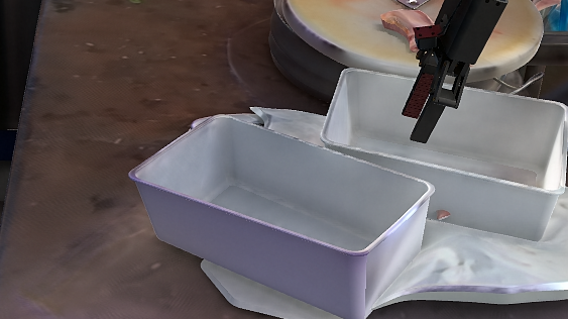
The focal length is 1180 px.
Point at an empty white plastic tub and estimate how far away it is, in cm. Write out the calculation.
Location: (248, 220)
Edge pixels: (136, 167), (412, 259)
Size in pixels = sqrt((412 - 136)^2 + (259 - 167)^2) = 291 px
Real size ≈ 36.1 cm
Distance from the camera = focal length * real size / size in pixels = 1180 * 36.1 / 291 = 146.4 cm
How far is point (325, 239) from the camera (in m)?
1.531
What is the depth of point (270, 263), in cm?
140.0
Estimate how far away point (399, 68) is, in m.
1.716
